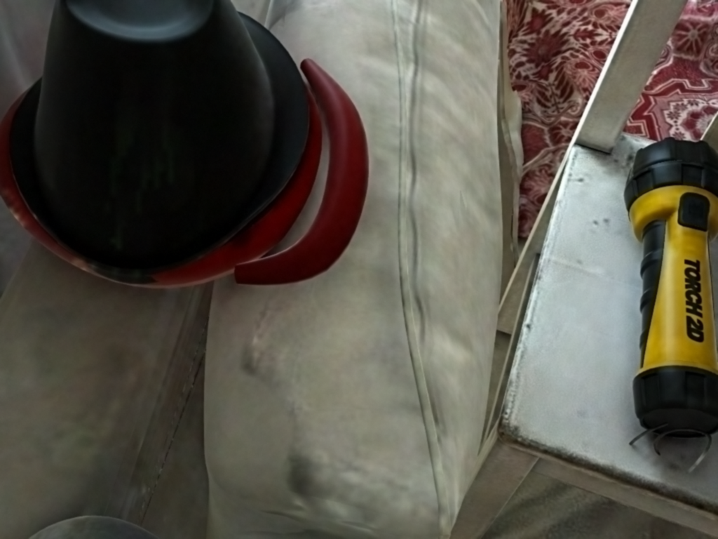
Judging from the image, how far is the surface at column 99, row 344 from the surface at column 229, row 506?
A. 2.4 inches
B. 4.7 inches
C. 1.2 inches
B
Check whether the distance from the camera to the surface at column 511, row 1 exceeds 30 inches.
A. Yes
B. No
A
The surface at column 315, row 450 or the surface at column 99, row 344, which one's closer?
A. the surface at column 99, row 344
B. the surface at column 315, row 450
B
